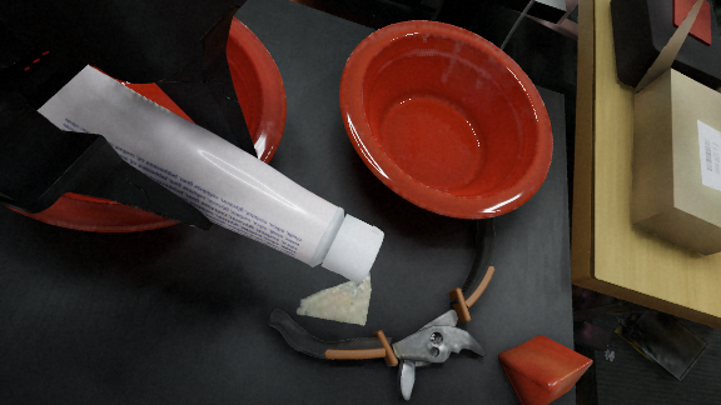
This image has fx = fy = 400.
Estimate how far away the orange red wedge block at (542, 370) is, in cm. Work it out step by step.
Actual size ≈ 5.3 cm
Opposite edges: (512, 386), (578, 353)
Size in pixels = sqrt((578 - 512)^2 + (386 - 353)^2) = 74 px
Depth = focal length * actual size / size in pixels = 400 * 5.3 / 74 = 28.6 cm
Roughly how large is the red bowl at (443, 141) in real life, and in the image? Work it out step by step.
Actual size ≈ 17.4 cm
Opposite edges: (364, 38), (527, 201)
Size in pixels = sqrt((527 - 364)^2 + (201 - 38)^2) = 231 px
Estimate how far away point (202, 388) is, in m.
0.238
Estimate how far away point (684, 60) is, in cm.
38.0
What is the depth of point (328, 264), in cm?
18.9
